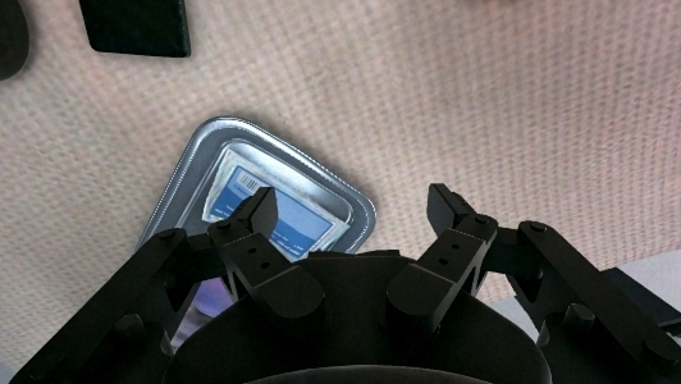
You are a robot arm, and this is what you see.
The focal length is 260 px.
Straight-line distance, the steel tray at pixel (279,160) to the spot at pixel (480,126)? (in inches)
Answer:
7.8 inches
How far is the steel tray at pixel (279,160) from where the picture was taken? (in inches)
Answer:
10.2 inches
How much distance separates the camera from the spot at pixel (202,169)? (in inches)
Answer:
10.2 inches
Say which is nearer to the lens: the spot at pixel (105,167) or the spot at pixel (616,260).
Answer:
The spot at pixel (105,167)
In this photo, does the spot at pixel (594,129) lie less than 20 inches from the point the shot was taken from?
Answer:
Yes
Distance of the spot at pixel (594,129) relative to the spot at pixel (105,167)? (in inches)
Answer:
18.9 inches
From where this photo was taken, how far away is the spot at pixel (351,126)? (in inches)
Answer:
9.8 inches
